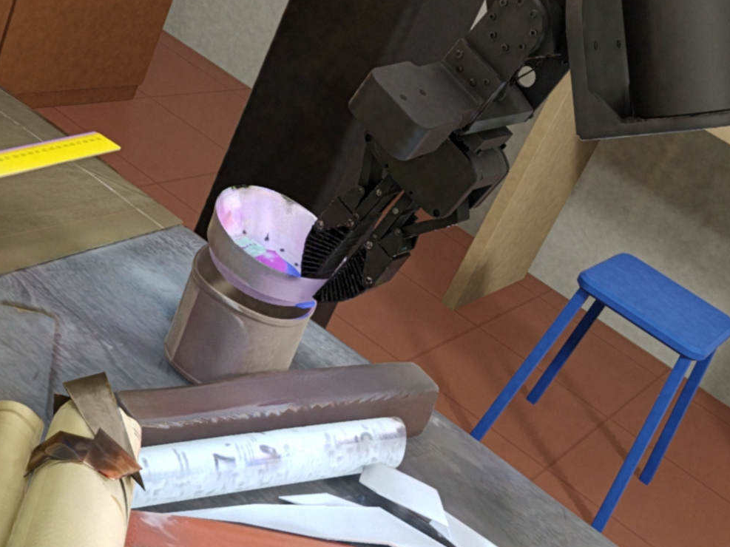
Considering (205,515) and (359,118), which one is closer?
(359,118)

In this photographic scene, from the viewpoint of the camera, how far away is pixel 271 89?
1352 mm

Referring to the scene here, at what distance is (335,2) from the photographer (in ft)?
4.235

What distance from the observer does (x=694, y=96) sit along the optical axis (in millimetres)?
684

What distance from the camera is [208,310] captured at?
871 mm

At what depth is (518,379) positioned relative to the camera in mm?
2606

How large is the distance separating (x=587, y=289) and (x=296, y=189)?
1263 mm

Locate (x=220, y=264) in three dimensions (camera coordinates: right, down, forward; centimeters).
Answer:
(-10.3, -0.7, 86.7)

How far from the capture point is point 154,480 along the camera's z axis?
2.425 feet

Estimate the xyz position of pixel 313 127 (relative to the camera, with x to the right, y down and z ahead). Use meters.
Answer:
(-0.056, -0.160, 1.331)

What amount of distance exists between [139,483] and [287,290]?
0.763 ft

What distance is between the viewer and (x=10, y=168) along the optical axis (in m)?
1.057

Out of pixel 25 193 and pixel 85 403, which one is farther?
pixel 25 193

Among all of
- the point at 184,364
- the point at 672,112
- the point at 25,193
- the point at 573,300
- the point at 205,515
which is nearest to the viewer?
the point at 672,112

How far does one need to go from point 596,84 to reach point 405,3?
55.9 centimetres

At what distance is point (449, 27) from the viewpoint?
1.335m

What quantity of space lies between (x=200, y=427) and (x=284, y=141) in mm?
616
